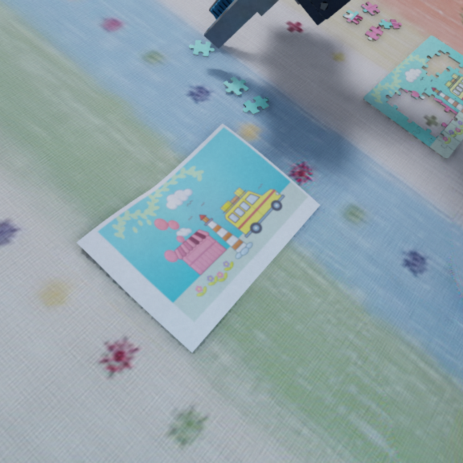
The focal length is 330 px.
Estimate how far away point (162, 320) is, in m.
0.219
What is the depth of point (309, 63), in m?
0.344
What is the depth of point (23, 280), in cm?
22.0
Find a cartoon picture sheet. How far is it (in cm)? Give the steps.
Pixel: (194, 218)
Endpoints: (133, 298), (263, 155)
Apparent size = sqrt((263 - 133)**2 + (298 - 155)**2) = 193 px
Real size ~ 15.0 cm
Distance from the camera = focal length * real size / apparent size = 330 * 15.0 / 193 = 25.6 cm
